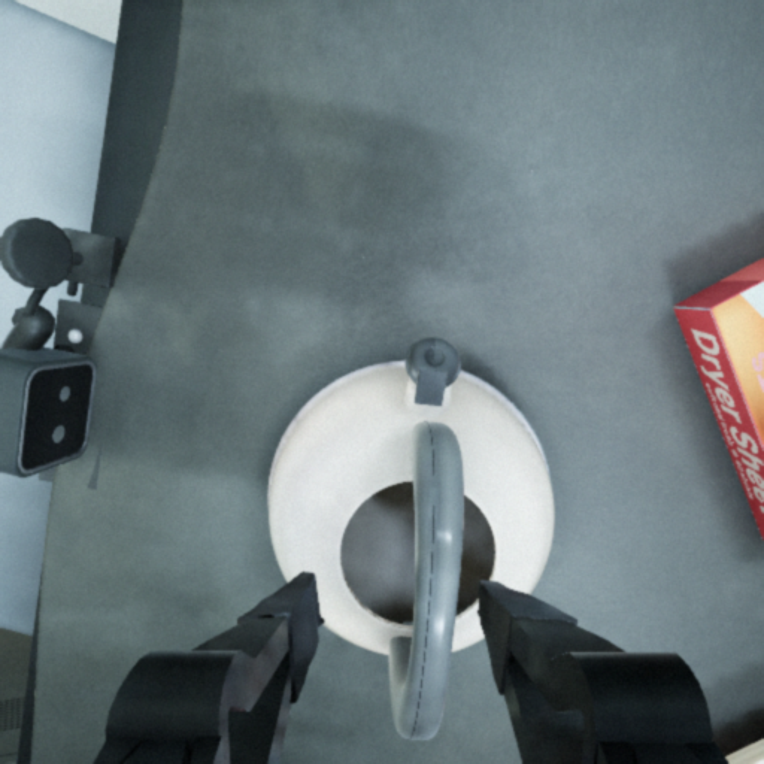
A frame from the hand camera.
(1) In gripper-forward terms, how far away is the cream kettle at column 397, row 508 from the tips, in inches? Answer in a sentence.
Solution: Ignoring sideways offset, the cream kettle is ahead of the fingertips along the tool axis by 4.1 inches.
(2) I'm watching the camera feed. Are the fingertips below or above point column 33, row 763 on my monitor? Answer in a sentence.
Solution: In the 2D image, the fingertips are above point column 33, row 763.
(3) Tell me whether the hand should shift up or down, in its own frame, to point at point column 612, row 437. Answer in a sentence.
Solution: To aim directly at point column 612, row 437, the end effector must shift, in its own frame, up.
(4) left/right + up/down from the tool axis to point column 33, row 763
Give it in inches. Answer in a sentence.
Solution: The sideways and vertical offset from the gripper's axis to point column 33, row 763 is 7.0 inches left and 5.5 inches down.
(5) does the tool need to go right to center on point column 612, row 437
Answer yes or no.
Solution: Yes.
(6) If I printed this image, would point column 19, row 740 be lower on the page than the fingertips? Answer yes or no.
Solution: Yes.
